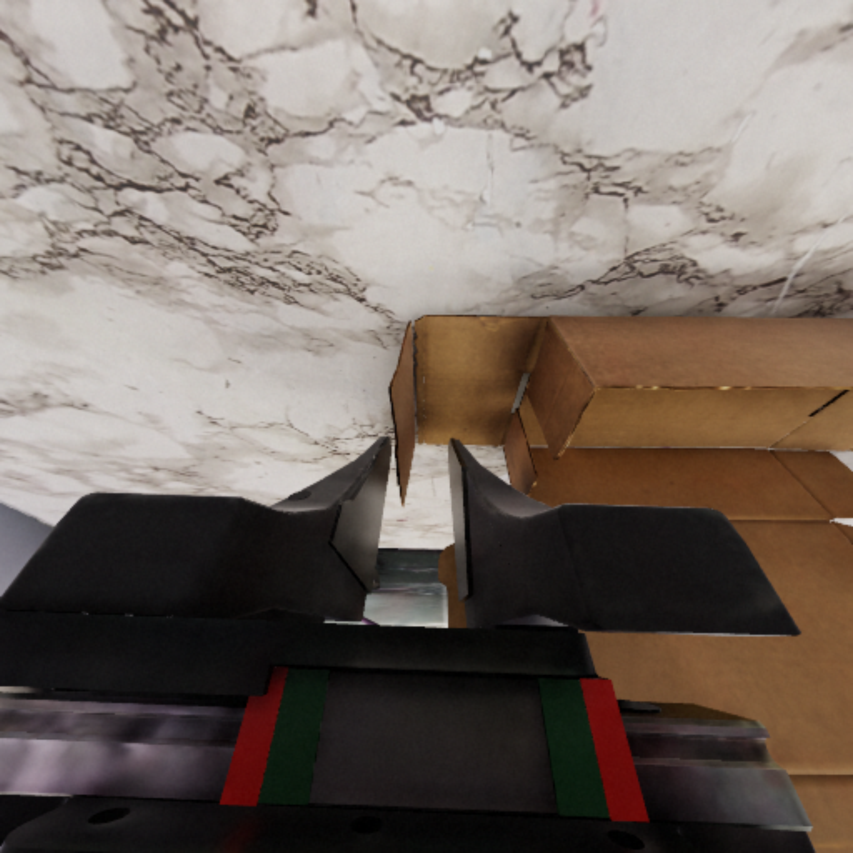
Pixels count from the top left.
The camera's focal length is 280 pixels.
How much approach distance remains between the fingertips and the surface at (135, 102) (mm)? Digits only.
45
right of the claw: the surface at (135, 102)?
No
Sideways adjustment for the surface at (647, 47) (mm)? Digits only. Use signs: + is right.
60
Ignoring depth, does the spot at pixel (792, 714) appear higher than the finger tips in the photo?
No
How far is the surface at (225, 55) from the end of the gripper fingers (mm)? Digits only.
132
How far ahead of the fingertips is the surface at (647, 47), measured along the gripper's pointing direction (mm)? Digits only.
49
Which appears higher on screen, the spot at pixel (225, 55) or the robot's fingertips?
The spot at pixel (225, 55)
